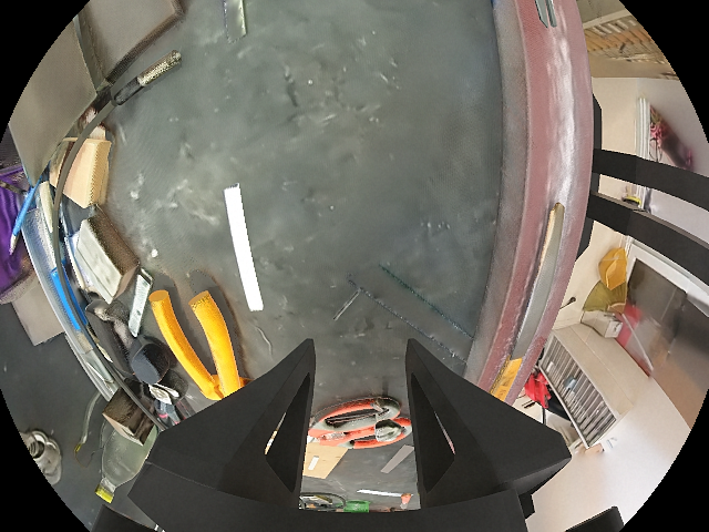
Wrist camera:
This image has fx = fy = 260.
Taking 22 cm as the threshold, is the point at (x=306, y=381) beyond it from the camera?
Answer:
No
Is distance camera to the yellow handled pliers at (x=213, y=326) smaller than 7 cm?
Answer:
No
What depth would a depth sensor at the camera report for the rectangular block at (x=92, y=251)?
Answer:
12.3 cm
If you measured from the camera, would the point at (x=541, y=266) or the white strip at (x=254, y=299) be closer?
Answer:
The point at (x=541, y=266)
From this vantage point, how far off is the orange grey scissors at (x=330, y=436)?
Answer:
23.2 cm
Say how far the rectangular block at (x=92, y=251) is from the white strip at (x=254, y=299).
Answer:
14.2 cm
How far back from the lens is the small drawer rack at (x=583, y=391)?
Answer:
80.4 cm
